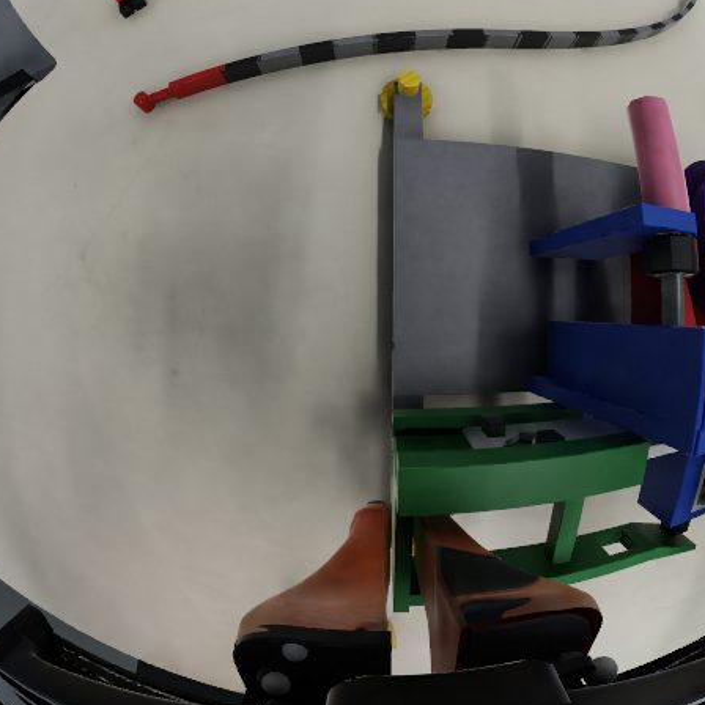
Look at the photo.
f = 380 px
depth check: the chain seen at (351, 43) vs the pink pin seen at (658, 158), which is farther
the chain
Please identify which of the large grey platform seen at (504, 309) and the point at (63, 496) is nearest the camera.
the large grey platform seen at (504, 309)
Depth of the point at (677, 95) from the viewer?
about 12.9 cm
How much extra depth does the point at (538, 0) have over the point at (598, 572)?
about 3.0 cm
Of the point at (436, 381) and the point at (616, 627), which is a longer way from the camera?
the point at (616, 627)
